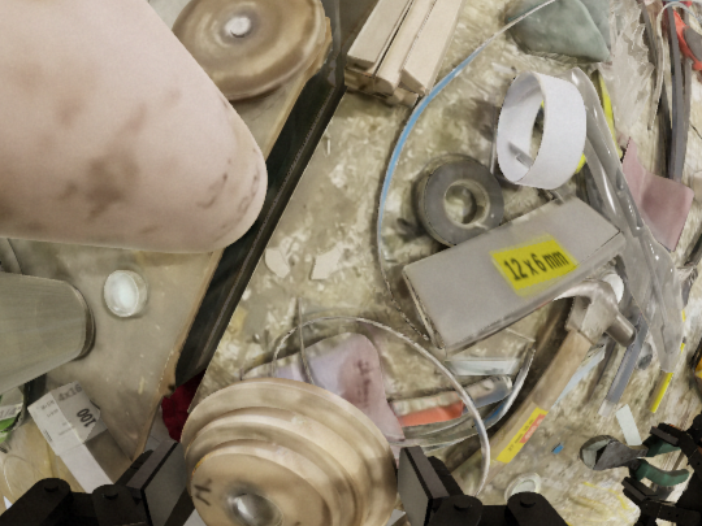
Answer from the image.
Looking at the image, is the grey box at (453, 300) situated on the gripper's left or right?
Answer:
Right
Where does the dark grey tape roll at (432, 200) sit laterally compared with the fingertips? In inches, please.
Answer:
Right by 3.8 inches
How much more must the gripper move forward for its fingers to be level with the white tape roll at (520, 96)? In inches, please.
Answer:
~4.0 inches
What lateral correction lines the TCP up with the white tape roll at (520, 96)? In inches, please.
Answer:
Right by 7.1 inches
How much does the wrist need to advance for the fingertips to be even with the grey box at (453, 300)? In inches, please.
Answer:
~3.0 inches
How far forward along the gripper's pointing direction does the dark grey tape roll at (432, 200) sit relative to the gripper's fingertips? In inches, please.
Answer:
~4.6 inches
